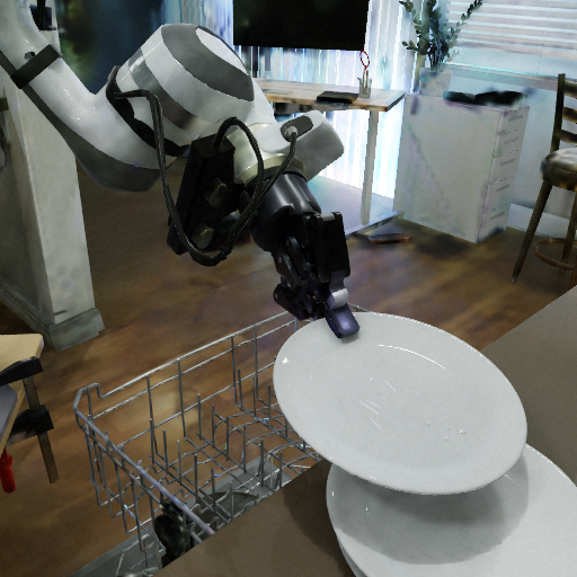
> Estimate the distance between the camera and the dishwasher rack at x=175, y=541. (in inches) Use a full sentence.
The distance between the lens and the dishwasher rack at x=175, y=541 is 27.6 inches.
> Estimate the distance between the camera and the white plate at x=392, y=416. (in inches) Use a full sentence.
The distance between the lens and the white plate at x=392, y=416 is 18.9 inches.
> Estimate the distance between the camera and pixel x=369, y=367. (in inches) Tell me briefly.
The distance between the lens and pixel x=369, y=367 is 20.7 inches.
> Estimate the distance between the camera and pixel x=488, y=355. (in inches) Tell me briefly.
The distance between the lens and pixel x=488, y=355 is 28.0 inches.
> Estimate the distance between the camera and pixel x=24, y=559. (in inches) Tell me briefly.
The distance between the lens and pixel x=24, y=559 is 60.0 inches.
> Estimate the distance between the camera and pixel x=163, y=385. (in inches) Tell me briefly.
The distance between the lens and pixel x=163, y=385 is 85.4 inches.
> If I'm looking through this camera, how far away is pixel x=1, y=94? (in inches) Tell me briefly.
From the lens, pixel x=1, y=94 is about 78.8 inches away.
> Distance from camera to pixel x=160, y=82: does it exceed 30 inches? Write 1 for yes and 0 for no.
0
